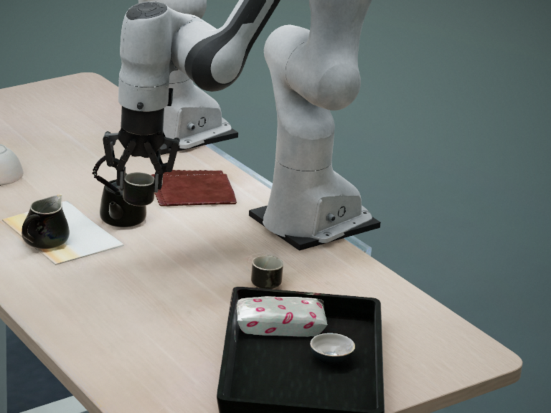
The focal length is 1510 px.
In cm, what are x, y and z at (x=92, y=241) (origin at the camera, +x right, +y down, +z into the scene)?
(-35.0, 6.8, 289.2)

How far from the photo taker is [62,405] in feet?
12.978

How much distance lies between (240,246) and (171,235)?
0.456 ft

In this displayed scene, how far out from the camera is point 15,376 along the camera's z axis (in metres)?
4.124

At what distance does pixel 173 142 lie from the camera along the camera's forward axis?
2.696 m

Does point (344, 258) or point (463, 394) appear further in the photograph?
point (344, 258)

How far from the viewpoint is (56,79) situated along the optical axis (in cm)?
362.6

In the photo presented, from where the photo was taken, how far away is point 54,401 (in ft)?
13.020

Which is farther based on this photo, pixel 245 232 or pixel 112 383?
pixel 245 232

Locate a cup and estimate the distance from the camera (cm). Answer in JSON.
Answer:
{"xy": [139, 188], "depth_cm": 271.6}

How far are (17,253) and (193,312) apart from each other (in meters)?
0.383

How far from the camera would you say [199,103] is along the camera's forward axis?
3320mm

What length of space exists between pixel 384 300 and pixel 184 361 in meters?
0.432

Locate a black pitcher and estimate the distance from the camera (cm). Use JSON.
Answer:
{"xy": [44, 223], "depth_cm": 282.9}

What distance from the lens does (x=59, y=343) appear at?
2566mm

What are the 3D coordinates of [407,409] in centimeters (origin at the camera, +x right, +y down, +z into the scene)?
(21.6, 33.1, 246.6)

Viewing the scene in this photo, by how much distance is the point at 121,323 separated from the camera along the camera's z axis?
2.638m

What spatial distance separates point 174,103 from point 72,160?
0.255 m

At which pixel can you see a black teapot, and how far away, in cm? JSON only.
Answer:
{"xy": [118, 206], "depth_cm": 292.5}

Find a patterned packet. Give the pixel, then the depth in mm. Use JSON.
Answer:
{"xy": [252, 318], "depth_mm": 2598}

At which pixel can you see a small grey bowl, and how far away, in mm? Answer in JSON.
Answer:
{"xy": [321, 345], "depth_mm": 2579}

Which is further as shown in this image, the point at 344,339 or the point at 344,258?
the point at 344,258
